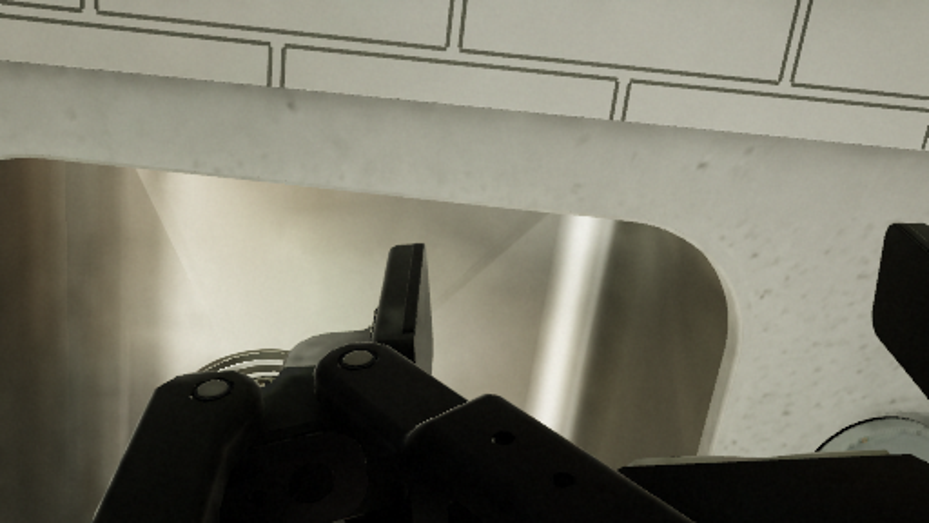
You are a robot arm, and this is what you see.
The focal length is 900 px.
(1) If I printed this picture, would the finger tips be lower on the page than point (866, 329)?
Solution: no
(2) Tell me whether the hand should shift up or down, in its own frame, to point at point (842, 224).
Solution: down
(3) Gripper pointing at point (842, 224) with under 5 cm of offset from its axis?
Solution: no
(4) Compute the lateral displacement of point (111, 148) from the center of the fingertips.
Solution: 13.6 cm left
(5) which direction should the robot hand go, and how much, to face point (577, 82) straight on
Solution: 0.2 cm left, 0.9 cm up
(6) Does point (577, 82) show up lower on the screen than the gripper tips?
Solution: no
